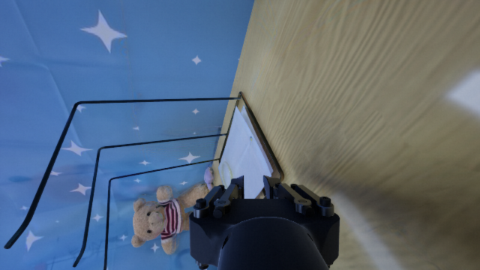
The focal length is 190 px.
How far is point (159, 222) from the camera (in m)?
0.659
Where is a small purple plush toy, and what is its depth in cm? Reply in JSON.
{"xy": [209, 177], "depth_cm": 65.5}
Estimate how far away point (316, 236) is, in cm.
9.9
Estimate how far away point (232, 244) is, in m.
0.080
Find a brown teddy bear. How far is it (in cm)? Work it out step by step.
Pixel: (152, 223)
Opposite edges: (168, 254), (172, 191)
Size in the image = sqrt((172 - 168)^2 + (254 - 191)^2) = 63 px
Real size: about 22.6 cm
Depth = focal length * real size / size in the image = 190 * 22.6 / 63 = 68.2 cm
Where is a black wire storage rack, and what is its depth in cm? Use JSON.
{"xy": [20, 229], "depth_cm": 16.9}
